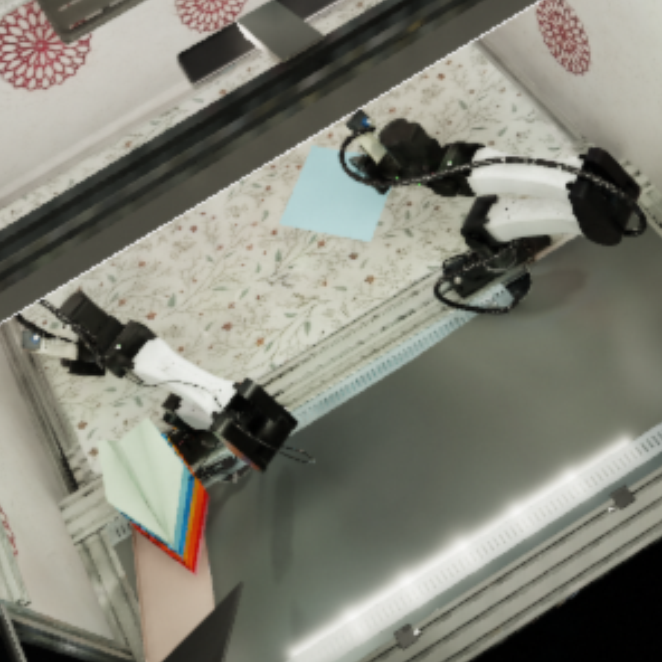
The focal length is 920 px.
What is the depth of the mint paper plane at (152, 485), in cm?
150.1
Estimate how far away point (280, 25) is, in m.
0.782
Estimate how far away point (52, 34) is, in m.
1.834
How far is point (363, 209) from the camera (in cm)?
182.9
